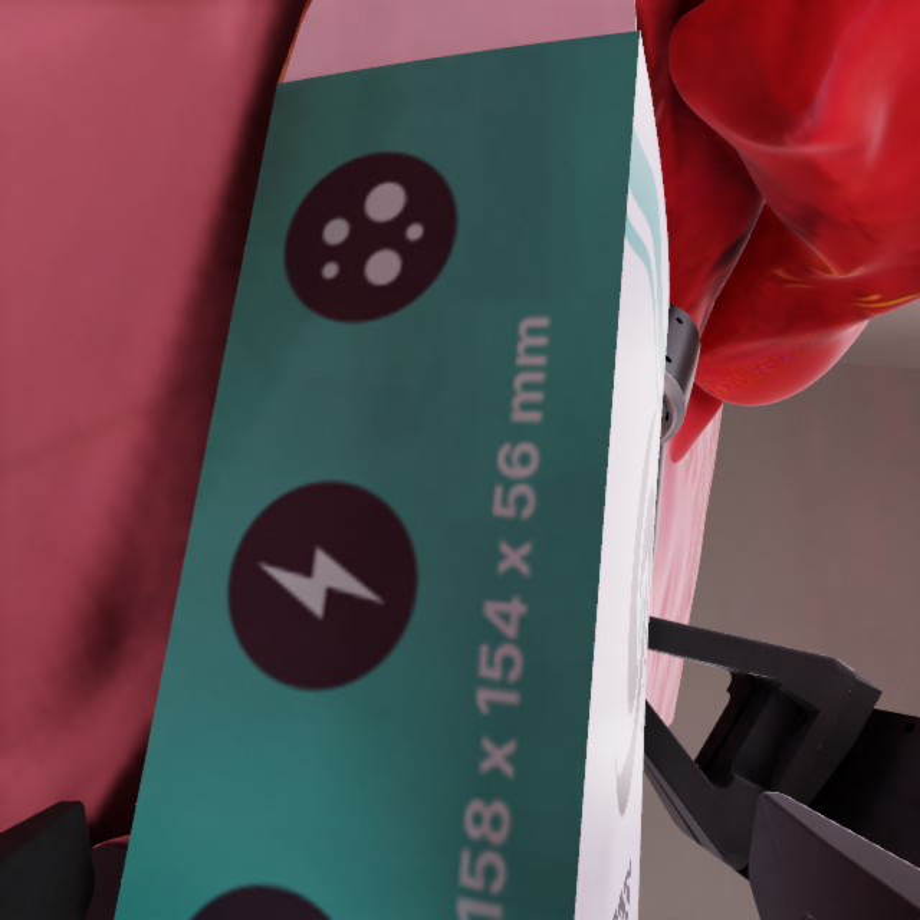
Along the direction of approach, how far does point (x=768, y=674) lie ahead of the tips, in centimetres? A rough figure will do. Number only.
12
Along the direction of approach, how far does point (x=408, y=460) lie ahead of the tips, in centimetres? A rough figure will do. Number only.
1
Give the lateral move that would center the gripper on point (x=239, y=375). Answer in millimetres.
left 26
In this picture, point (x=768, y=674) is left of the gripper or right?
right
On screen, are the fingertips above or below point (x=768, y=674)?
Below
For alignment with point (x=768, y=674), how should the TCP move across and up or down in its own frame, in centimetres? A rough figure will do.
right 10, then down 5
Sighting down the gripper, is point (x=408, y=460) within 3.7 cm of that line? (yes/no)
No
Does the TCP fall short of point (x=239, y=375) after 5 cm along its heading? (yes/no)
No
